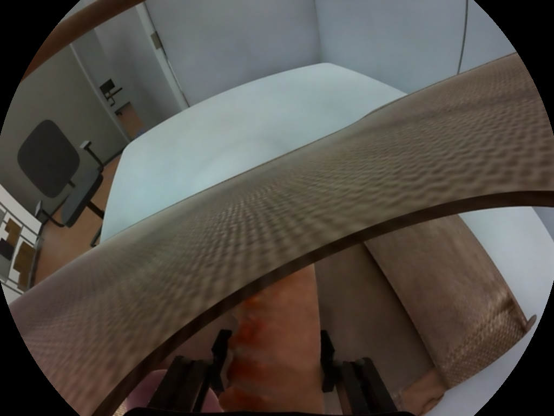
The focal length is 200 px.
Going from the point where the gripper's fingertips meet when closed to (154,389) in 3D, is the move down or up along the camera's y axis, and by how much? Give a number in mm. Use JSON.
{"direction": "down", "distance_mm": 24}

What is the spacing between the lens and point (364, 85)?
319mm

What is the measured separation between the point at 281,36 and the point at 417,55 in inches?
13.12

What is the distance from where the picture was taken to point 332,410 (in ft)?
0.252

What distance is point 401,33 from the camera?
0.204 m

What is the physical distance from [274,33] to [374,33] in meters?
0.245

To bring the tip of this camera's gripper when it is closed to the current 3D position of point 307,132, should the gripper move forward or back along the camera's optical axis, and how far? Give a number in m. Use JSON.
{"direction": "forward", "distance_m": 0.159}

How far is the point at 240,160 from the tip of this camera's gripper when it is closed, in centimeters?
20.4

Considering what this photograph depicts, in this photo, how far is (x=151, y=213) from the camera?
217 millimetres

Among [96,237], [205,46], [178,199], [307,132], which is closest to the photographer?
[178,199]

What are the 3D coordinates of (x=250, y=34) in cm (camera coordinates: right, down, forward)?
(-6.3, -41.5, 34.1)

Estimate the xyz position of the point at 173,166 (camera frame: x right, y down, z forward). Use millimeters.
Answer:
(-156, -63, 265)

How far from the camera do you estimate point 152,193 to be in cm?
23.9

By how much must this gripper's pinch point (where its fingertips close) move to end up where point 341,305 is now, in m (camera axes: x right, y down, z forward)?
(0.047, -0.005, 0.035)

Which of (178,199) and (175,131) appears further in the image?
(175,131)

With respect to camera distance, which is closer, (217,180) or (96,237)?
(217,180)

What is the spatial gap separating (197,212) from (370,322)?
0.131 meters

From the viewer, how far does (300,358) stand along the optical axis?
0.061m

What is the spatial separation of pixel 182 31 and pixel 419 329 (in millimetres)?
586

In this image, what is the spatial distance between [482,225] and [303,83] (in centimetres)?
39.9

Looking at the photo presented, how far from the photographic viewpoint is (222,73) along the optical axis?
0.393 metres

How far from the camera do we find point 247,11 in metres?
0.290

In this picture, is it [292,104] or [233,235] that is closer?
[233,235]

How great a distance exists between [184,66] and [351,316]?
530 millimetres

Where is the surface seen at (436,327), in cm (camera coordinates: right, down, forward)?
(11.0, 8.3, 8.6)

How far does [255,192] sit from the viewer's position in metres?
0.074

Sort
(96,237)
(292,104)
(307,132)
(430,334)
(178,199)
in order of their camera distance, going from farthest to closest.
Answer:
(96,237) > (292,104) > (307,132) > (178,199) > (430,334)
